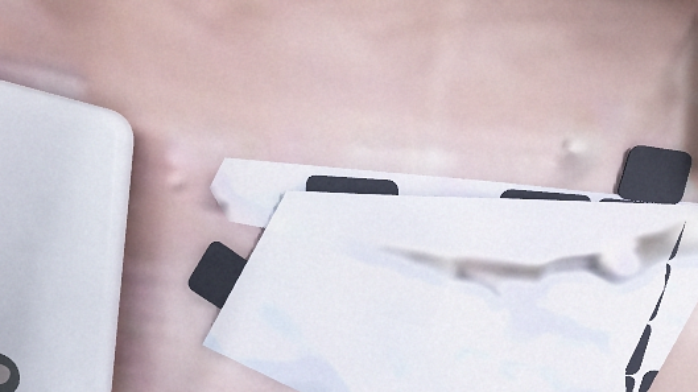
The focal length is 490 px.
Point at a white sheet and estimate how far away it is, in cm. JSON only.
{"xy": [577, 314], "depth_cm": 22.3}
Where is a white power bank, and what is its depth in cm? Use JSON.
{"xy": [42, 201], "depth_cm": 20.4}
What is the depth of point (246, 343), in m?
0.23
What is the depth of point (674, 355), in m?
0.23
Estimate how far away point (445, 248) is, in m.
0.21
